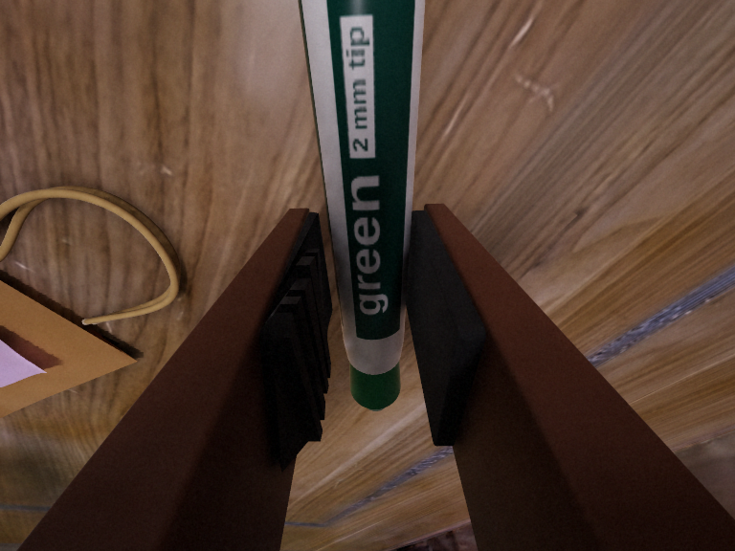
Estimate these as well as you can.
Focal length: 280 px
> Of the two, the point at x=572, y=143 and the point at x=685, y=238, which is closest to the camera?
the point at x=572, y=143
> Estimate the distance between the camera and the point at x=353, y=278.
~6.0cm
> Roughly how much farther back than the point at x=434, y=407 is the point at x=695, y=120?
~6.5cm
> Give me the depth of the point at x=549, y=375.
~2.4cm
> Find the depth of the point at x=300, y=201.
~11.9cm
